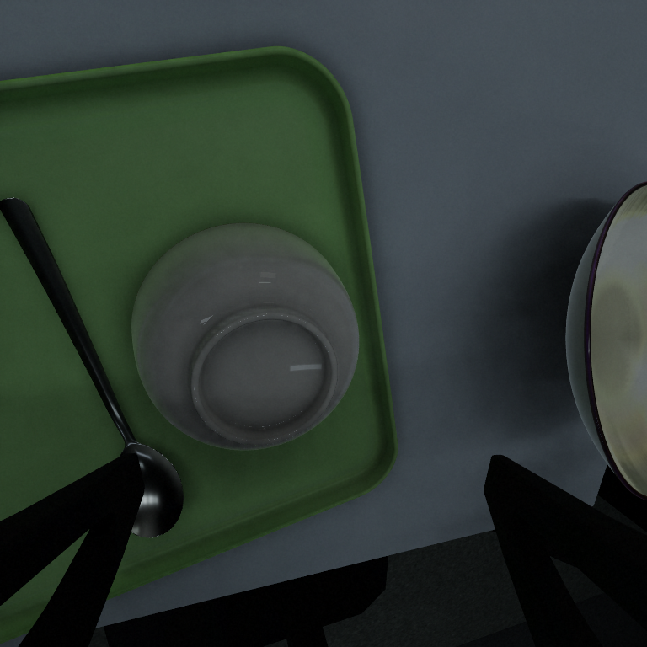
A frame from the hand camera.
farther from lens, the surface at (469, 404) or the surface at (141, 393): surface at (469, 404)
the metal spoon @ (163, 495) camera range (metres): 0.217
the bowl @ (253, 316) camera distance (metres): 0.138
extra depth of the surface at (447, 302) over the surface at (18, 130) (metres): 0.094
